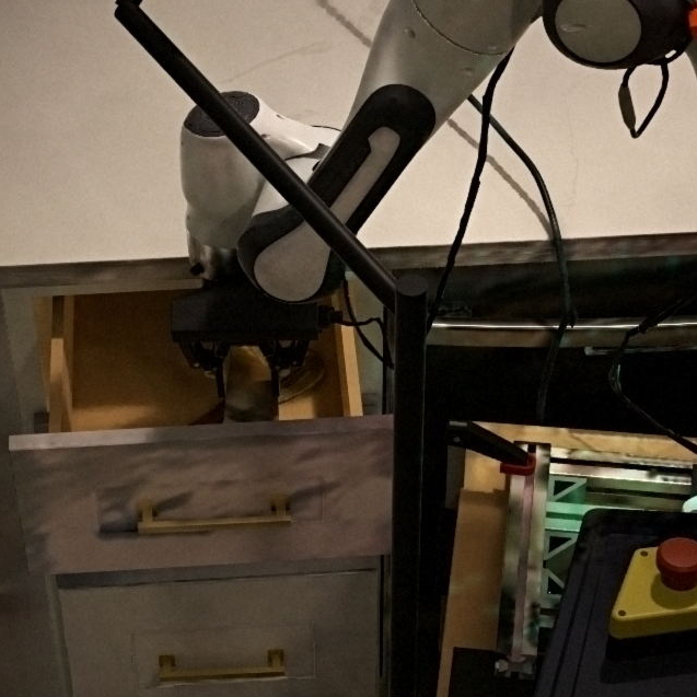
Which one's further back, the surface at (x=235, y=448) or the surface at (x=688, y=561)? Use a full sentence. Of the pair the surface at (x=235, y=448) and the surface at (x=688, y=561), the one farther out is the surface at (x=235, y=448).
Which sits closer to the camera, the surface at (x=229, y=93) or the surface at (x=680, y=401), in this frame? Use a full sentence. From the camera's viewpoint, the closer of the surface at (x=229, y=93) and the surface at (x=680, y=401) is the surface at (x=229, y=93).
i need the depth for the surface at (x=175, y=500)
Measure in feet. Use a full sentence. From the viewpoint of this photo, the surface at (x=175, y=500) is 7.1 feet away.
The surface at (x=23, y=159) is less than 20 feet from camera, true? Yes or no? yes
distance camera the surface at (x=26, y=588)
Measure in feet. Use a full sentence. The camera sees the surface at (x=26, y=588) at a depth of 8.5 feet.
